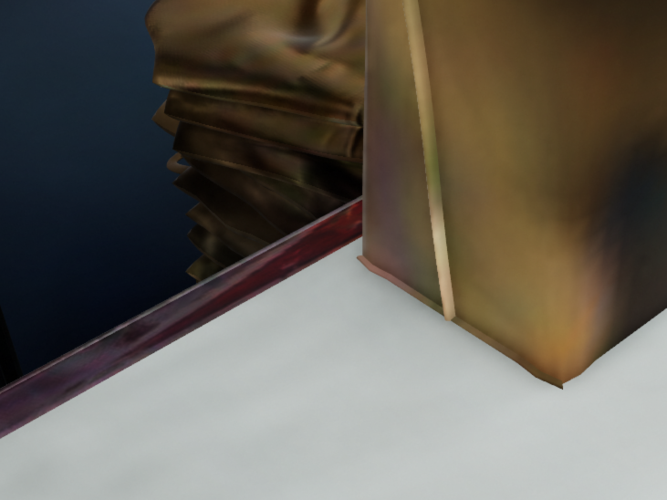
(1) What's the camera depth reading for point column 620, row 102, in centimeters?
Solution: Roughly 42.3cm.
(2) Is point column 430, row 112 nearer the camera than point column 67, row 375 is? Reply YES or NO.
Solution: YES.
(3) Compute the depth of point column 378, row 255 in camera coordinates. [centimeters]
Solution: Roughly 56.9cm.
